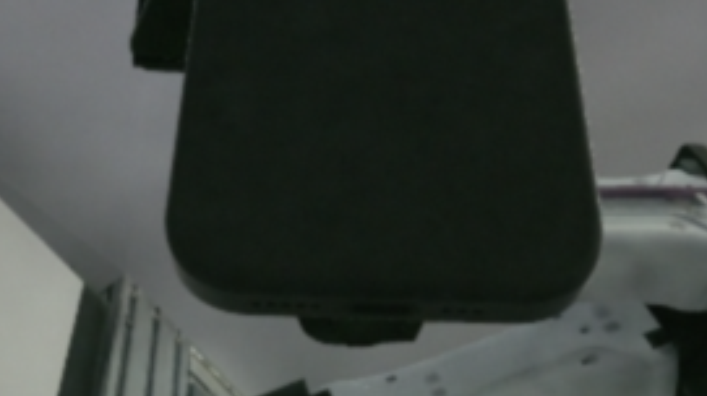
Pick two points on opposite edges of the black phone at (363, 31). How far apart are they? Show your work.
Physical span ≈ 7.4 cm
Edges: (190, 28), (573, 36)
Apparent span = √((573 − 190)² + (36 − 28)²) = 383 px
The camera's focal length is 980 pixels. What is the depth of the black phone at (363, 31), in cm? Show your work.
Distance from the camera = focal length × physical span ÷ apparent span = 980 × 7.4 ÷ 383 = 18.9 cm
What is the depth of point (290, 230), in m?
0.166
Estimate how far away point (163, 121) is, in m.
0.794
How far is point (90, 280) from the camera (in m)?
0.844
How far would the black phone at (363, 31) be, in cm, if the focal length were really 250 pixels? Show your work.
Distance from the camera = focal length × physical span ÷ apparent span = 250 × 7.4 ÷ 383 = 4.8 cm
